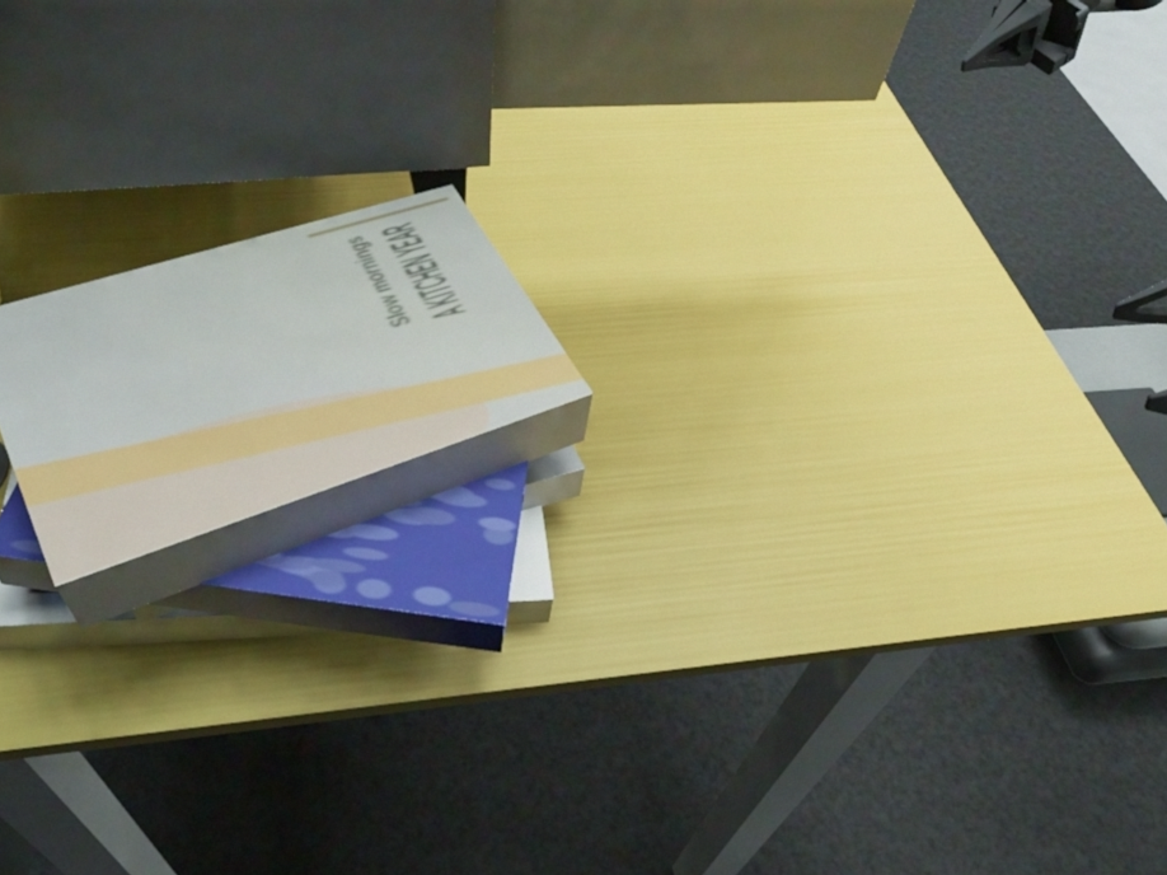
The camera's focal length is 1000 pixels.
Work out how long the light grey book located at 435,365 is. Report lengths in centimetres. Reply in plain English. Somewhere around 22.5 centimetres.
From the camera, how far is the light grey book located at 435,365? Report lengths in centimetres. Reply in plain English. Roughly 42.8 centimetres from the viewpoint.
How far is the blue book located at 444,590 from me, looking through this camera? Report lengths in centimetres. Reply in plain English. Depth: 39.9 centimetres.
